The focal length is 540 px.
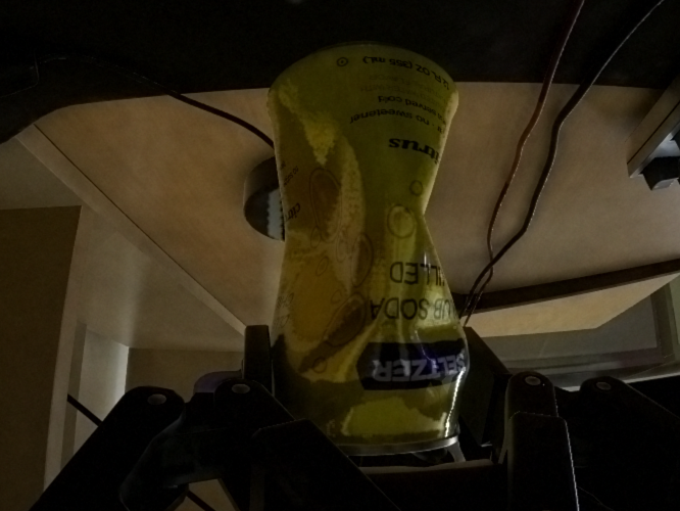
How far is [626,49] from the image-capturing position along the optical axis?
21.9cm

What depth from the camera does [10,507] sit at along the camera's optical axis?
270 mm

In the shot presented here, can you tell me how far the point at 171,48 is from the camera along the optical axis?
8.59 inches

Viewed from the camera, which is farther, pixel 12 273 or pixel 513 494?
pixel 12 273

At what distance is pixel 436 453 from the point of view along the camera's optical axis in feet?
1.49

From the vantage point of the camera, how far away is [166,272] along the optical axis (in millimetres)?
482

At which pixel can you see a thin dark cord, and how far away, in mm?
(232,117), 237 mm

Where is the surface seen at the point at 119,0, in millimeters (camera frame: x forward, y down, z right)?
(187, -102, -86)

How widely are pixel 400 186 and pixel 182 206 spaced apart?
0.947 feet

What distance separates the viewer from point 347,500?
0.08 metres

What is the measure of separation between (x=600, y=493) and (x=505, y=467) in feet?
0.14

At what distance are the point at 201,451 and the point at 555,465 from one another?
7.3 cm

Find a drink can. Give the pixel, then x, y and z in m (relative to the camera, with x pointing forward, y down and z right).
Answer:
(376, 168), at (0.131, -0.021, 0.009)

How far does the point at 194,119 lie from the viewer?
0.28m

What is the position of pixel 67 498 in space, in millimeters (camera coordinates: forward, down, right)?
(74, 40, -43)

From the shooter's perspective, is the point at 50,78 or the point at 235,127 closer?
the point at 50,78

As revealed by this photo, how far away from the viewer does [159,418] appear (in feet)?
0.34
